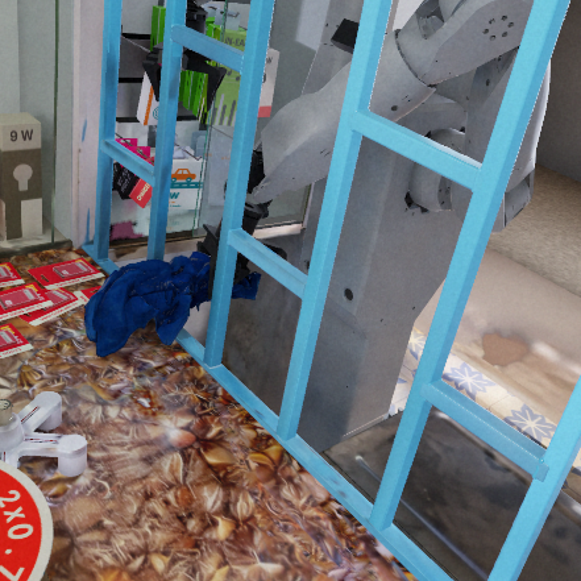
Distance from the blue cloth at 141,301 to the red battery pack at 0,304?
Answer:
Approx. 0.27 m
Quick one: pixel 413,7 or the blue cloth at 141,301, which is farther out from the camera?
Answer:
Pixel 413,7
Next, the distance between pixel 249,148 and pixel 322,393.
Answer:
Approx. 0.79 m
